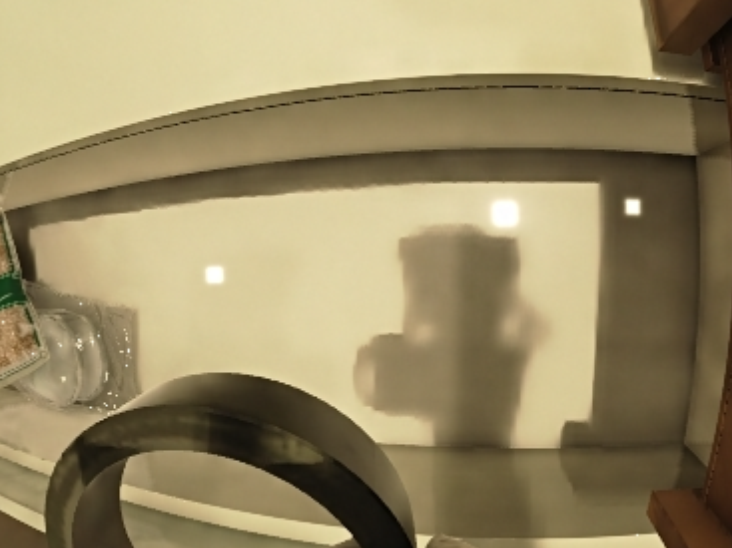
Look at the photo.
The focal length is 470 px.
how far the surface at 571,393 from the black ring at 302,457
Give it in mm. about 373mm
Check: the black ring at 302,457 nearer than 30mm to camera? no
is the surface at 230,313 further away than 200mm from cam yes
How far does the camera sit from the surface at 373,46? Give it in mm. about 196mm
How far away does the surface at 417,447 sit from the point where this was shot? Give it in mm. about 396mm
